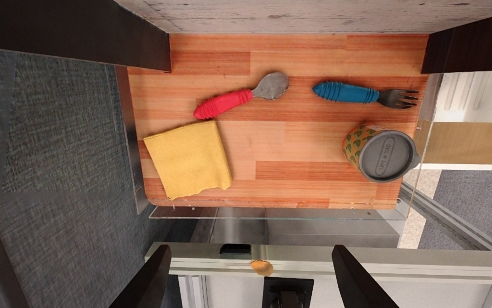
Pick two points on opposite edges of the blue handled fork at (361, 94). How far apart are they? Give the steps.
Real size ~ 11.7 cm
Opposite edges: (312, 89), (397, 98)
Apparent size = sqrt((397 - 312)**2 + (98 - 89)**2) = 85 px
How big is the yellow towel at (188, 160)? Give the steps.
Real size ~ 10.3 cm
Opposite edges: (178, 127), (198, 193)
Apparent size = sqrt((198 - 178)**2 + (193 - 127)**2) = 69 px
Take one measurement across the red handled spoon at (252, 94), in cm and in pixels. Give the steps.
Real size ~ 13.3 cm
Opposite edges: (197, 118), (289, 79)
Apparent size = sqrt((289 - 197)**2 + (118 - 79)**2) = 100 px
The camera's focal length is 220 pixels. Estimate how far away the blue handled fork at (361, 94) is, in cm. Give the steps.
Distance = focal length * real size / apparent size = 220 * 11.7 / 85 = 30.3 cm
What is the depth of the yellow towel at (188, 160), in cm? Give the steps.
Distance = focal length * real size / apparent size = 220 * 10.3 / 69 = 32.8 cm
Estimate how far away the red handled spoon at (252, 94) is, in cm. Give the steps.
Distance = focal length * real size / apparent size = 220 * 13.3 / 100 = 29.3 cm
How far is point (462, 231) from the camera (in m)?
0.496
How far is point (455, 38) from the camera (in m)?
0.235
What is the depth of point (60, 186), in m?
0.227
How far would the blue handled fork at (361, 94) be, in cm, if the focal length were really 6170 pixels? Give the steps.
Distance = focal length * real size / apparent size = 6170 * 11.7 / 85 = 849.3 cm
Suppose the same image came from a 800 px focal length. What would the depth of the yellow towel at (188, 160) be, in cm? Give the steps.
Distance = focal length * real size / apparent size = 800 * 10.3 / 69 = 119.4 cm
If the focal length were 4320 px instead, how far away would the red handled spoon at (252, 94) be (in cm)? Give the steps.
Distance = focal length * real size / apparent size = 4320 * 13.3 / 100 = 574.6 cm
